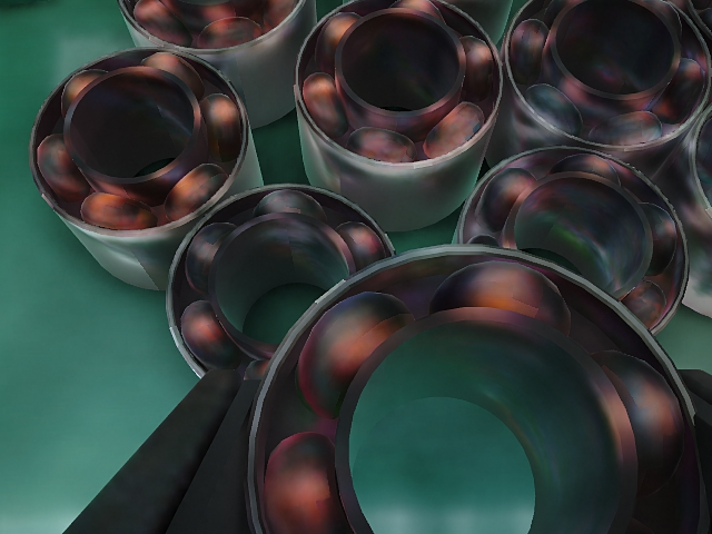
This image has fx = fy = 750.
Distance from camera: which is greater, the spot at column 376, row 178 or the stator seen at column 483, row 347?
The spot at column 376, row 178 is farther.
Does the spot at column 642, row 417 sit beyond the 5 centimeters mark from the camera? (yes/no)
yes
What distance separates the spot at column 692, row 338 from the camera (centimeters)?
Somewhere near 17.3 centimeters.
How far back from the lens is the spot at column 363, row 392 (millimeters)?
I'd estimate 71 millimeters.
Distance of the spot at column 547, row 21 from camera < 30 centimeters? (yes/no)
yes
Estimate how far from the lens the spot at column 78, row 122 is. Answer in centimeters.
I'd estimate 15.4 centimeters.
